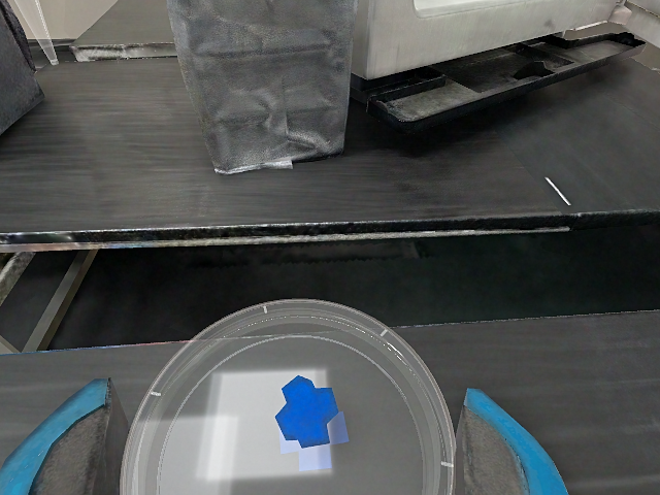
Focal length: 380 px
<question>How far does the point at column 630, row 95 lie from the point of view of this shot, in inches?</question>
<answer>13.3</answer>
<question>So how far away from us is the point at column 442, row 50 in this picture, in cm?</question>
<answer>26.8</answer>
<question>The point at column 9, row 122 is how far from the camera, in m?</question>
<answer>0.271</answer>
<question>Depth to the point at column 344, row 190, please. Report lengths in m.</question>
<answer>0.231</answer>
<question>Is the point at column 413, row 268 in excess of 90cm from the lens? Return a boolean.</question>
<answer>False</answer>
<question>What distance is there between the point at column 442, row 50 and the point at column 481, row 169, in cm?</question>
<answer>9.2</answer>
